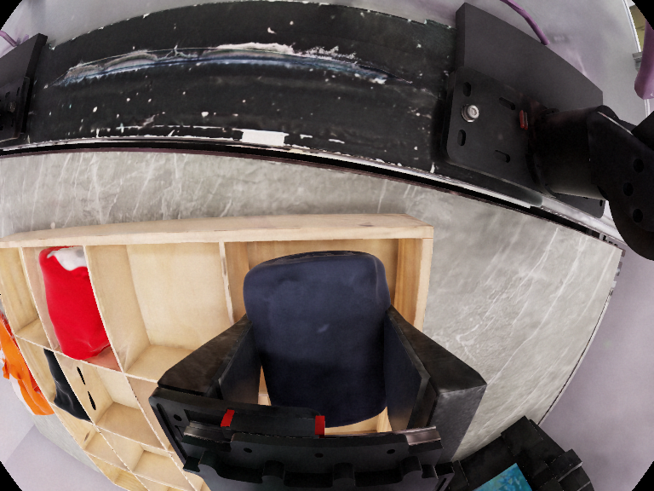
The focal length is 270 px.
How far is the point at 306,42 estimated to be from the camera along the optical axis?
0.490 ft

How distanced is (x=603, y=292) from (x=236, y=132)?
45.0cm

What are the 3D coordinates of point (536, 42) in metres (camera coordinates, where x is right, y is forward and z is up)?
(0.177, 0.131, 0.171)

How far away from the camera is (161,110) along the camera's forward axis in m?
0.158

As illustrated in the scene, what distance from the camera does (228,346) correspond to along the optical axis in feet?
0.337

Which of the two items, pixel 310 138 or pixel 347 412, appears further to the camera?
pixel 310 138

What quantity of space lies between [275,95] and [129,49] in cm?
14.5

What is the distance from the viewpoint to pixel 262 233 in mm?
135

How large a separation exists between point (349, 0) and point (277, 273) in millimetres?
199

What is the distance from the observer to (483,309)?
20.8 centimetres

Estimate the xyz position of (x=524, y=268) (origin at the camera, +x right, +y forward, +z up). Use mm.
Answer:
(181, 201, -21)

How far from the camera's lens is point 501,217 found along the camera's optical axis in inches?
7.42

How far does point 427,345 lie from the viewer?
10.4 centimetres

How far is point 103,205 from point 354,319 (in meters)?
0.223

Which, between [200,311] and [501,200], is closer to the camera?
[200,311]

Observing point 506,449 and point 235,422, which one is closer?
point 235,422

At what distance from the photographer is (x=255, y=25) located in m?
0.143
